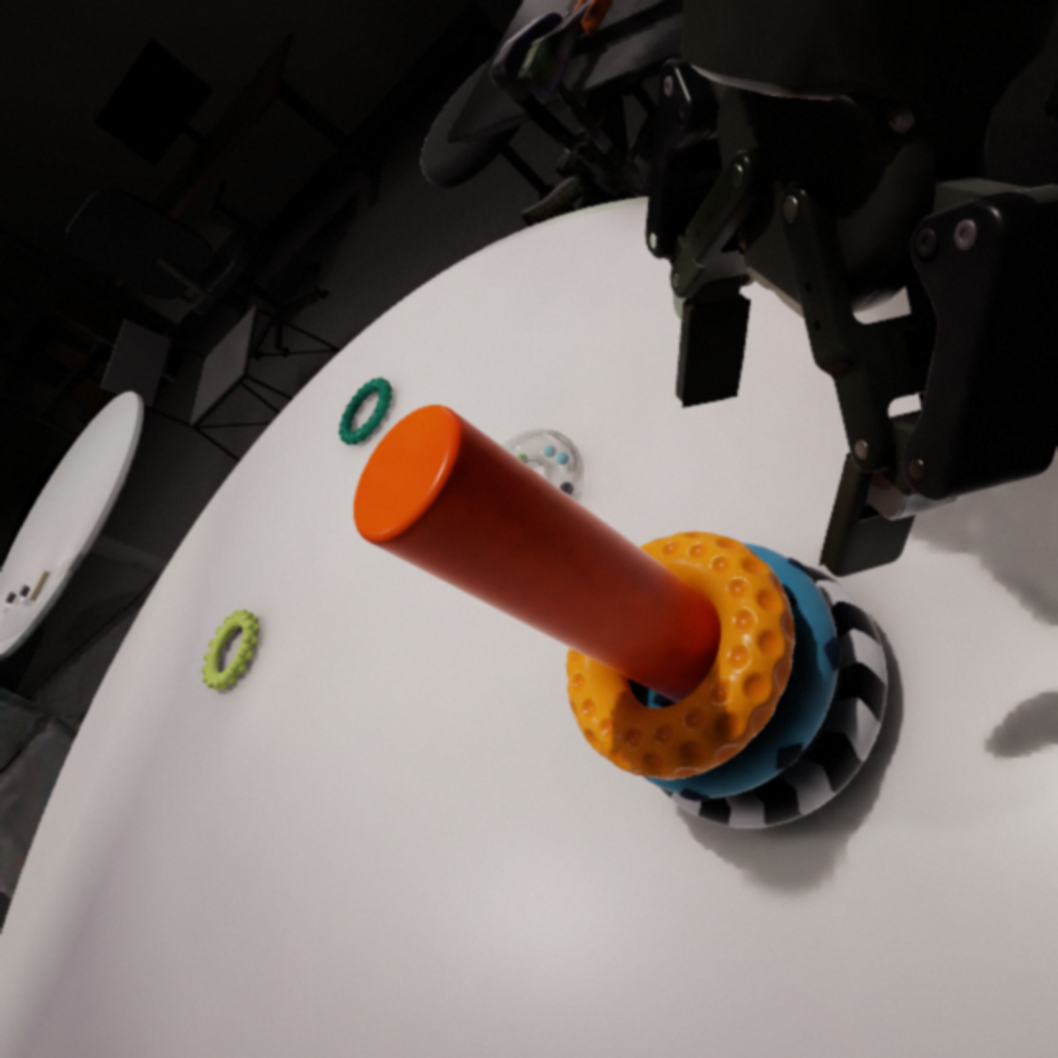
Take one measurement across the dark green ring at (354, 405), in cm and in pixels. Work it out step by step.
Actual size: about 6.3 cm
Edge pixels: (343, 441), (389, 381)
Apparent size = sqrt((389 - 343)^2 + (441 - 381)^2) = 76 px
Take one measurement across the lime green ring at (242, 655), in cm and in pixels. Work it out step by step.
Actual size: about 6.8 cm
Edge pixels: (215, 690), (245, 610)
Apparent size = sqrt((245 - 215)^2 + (690 - 610)^2) = 85 px
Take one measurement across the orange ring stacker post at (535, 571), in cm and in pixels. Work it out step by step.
Actual size: about 3.8 cm
Edge pixels: (512, 616), (574, 499)
Apparent size = sqrt((574 - 512)^2 + (616 - 499)^2) = 132 px
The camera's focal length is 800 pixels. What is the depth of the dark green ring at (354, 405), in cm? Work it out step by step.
Distance = focal length * actual size / apparent size = 800 * 6.3 / 76 = 66.3 cm
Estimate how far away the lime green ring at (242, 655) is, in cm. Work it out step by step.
Distance = focal length * actual size / apparent size = 800 * 6.8 / 85 = 64.0 cm
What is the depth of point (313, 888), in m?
0.463
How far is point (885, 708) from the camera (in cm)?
28.9
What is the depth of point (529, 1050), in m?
0.325
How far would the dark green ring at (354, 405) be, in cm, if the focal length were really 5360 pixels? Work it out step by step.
Distance = focal length * actual size / apparent size = 5360 * 6.3 / 76 = 444.3 cm
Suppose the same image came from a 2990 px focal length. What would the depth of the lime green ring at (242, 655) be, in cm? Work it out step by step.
Distance = focal length * actual size / apparent size = 2990 * 6.8 / 85 = 239.2 cm
